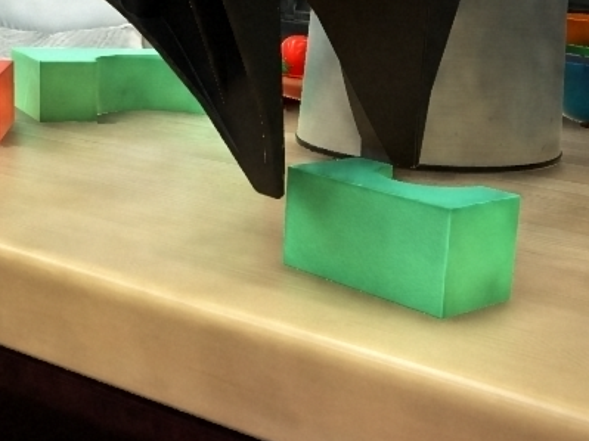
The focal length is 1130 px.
Prompt: Length of the small green block seen at <430, 232> (longest side)?
Response: Around 82 millimeters long.

Prompt: From this photo, how wide is the small green block seen at <430, 232>?
Response: Somewhere near 39 millimeters.

